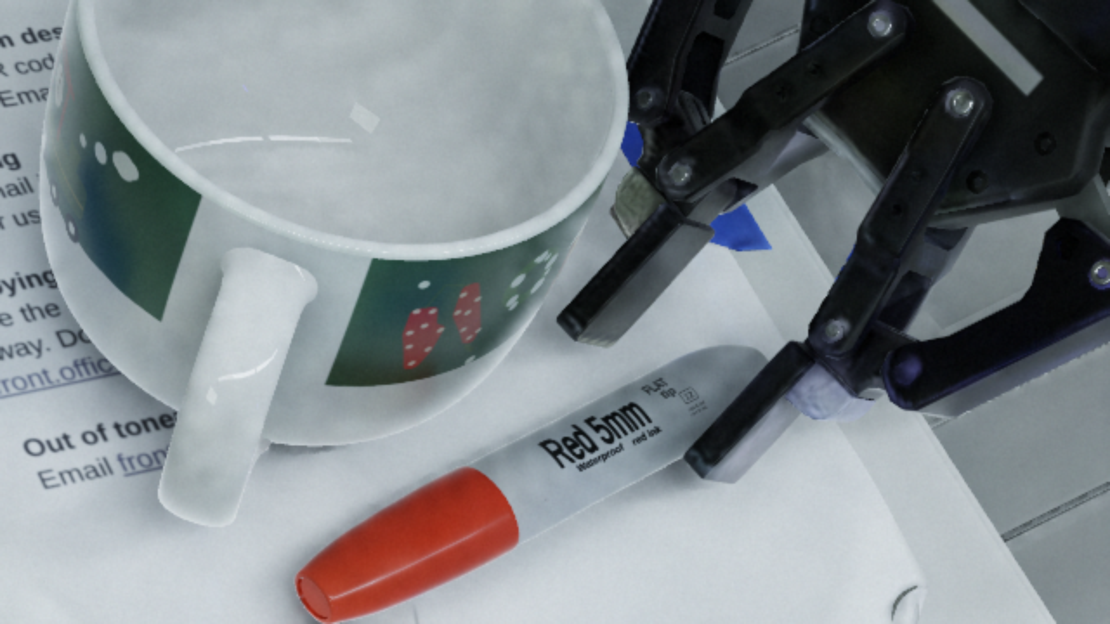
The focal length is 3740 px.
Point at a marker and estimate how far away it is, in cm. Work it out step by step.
Position in the image: (540, 465)
Edge pixels: (607, 393), (648, 475)
Size in the image = sqrt((648 - 607)^2 + (475 - 393)^2) = 92 px
Physical size: about 2.1 cm
Depth = focal length * physical size / size in the image = 3740 * 2.1 / 92 = 85.4 cm
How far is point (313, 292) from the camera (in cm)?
75.4
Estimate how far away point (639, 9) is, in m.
0.952
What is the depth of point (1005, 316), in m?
0.796
